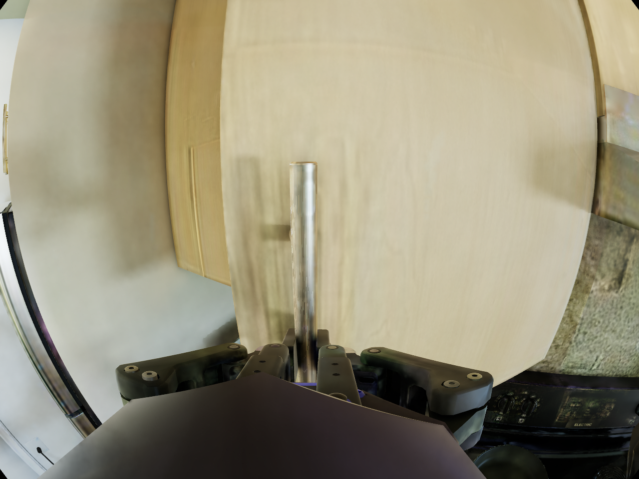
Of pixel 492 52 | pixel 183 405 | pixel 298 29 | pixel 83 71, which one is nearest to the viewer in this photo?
pixel 183 405

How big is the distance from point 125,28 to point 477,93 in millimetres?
689

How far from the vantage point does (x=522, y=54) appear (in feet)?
0.48

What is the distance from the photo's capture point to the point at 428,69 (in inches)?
5.43

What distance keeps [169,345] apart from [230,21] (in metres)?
0.76

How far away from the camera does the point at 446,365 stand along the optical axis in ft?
0.28

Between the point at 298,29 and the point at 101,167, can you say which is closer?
the point at 298,29

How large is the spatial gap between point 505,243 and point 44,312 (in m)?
0.73

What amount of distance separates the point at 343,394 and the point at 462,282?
167mm

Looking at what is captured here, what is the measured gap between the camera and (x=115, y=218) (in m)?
0.47

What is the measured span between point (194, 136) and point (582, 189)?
65.4 centimetres

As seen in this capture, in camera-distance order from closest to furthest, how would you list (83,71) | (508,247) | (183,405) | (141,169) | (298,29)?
(183,405) < (298,29) < (508,247) < (83,71) < (141,169)

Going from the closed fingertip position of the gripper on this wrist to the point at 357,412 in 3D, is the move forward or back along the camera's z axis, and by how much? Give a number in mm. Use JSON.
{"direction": "back", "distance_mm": 129}

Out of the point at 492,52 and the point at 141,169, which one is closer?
the point at 492,52

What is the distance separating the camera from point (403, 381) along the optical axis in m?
0.09

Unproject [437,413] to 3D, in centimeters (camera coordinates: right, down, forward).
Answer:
(3.6, 5.4, 6.6)

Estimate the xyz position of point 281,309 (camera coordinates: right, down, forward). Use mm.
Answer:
(-23, 43, 164)

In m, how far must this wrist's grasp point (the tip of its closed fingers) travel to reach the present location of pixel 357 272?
0.06

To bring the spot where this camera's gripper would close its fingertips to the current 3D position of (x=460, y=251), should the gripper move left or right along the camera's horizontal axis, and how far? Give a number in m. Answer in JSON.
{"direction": "right", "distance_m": 0.110}

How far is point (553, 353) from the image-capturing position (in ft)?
1.64

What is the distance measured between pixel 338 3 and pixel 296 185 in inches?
4.63

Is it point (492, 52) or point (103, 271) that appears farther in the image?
point (103, 271)

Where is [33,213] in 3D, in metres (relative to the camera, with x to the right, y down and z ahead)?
(-0.530, -0.049, 0.300)

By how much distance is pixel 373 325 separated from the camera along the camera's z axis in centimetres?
18.2

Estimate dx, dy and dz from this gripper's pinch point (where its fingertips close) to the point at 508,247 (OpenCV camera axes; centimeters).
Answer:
(16.9, -5.9, 3.5)

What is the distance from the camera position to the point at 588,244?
41.4 cm

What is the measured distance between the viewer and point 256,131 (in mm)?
131
